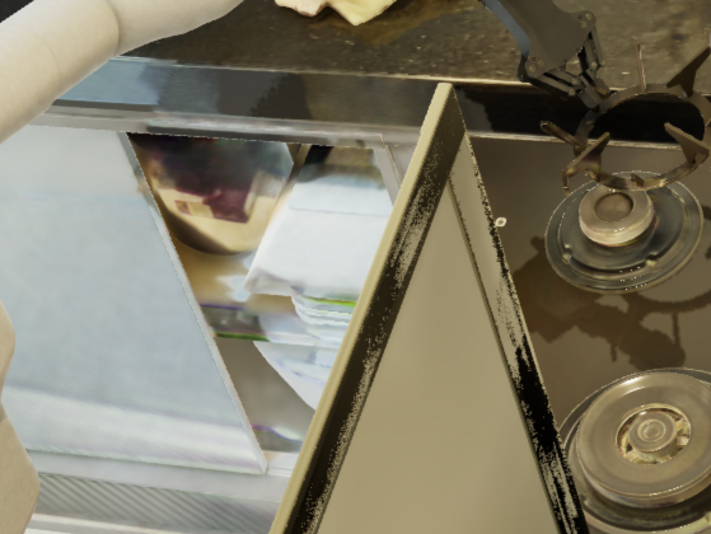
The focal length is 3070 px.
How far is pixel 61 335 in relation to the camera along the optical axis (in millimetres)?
3651

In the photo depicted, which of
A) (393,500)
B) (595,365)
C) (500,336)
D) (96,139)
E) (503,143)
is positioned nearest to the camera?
(393,500)

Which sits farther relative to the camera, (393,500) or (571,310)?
(571,310)

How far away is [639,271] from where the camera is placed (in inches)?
110.95

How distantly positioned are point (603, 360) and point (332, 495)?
1.543 meters

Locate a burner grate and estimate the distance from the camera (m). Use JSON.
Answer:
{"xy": [677, 84], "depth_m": 2.816}

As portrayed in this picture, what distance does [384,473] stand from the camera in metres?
1.298

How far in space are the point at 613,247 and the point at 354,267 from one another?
0.643 metres

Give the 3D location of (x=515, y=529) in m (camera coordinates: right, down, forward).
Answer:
(0.077, 0.126, 1.469)

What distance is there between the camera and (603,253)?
9.319 feet

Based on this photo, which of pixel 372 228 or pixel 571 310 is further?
pixel 372 228

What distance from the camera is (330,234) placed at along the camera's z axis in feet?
11.158

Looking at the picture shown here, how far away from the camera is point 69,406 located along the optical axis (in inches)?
148.43

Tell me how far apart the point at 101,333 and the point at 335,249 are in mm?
357

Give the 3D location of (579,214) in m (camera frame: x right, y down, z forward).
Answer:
(0.210, -0.050, 2.880)

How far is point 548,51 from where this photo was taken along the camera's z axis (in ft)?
9.226

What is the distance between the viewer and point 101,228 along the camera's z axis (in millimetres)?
3456

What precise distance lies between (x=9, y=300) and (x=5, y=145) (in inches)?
11.68
